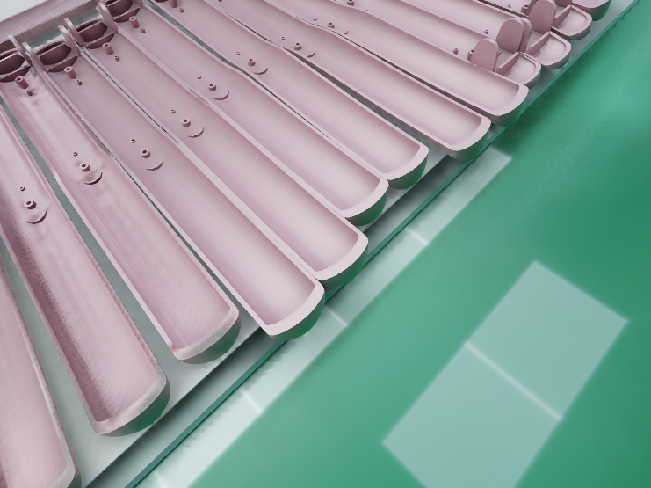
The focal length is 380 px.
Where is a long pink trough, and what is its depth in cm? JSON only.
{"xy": [257, 261], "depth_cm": 17.3}
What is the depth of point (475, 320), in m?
0.184
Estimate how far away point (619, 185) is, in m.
0.215
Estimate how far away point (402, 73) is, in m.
0.215
